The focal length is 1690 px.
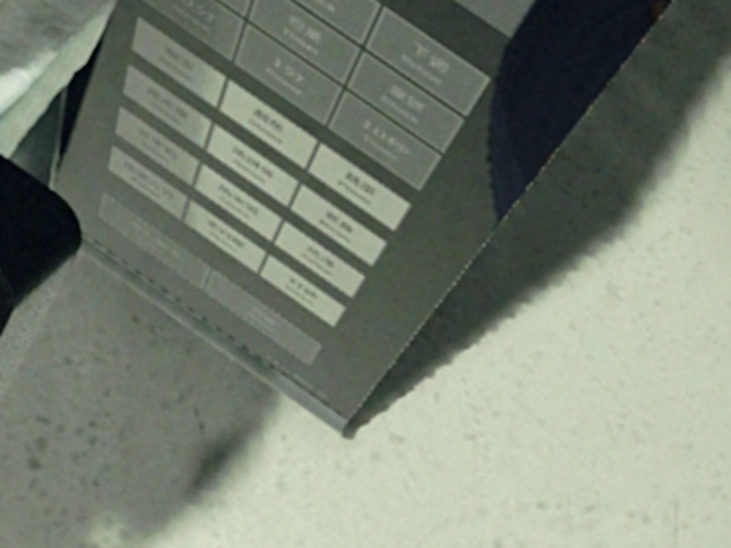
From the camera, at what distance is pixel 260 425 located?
47.5cm

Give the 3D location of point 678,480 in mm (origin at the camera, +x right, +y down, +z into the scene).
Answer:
(91, 59, 497)

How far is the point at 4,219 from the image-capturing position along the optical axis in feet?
0.666

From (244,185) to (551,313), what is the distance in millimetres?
168

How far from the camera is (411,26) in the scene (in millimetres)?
279

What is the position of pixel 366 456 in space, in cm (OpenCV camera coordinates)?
(0.0, 5.1, 47.9)

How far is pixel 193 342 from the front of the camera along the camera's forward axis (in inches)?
18.86

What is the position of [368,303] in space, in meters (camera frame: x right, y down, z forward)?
(0.001, 0.006, 0.375)

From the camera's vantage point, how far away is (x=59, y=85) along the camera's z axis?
273 mm

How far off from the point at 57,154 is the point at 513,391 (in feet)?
0.524

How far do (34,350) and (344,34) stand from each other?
0.679 feet

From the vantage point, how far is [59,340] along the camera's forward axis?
0.471 m

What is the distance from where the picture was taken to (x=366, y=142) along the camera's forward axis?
318mm

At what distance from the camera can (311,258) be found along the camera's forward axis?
0.373m

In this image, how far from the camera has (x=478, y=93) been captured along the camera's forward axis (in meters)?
0.284
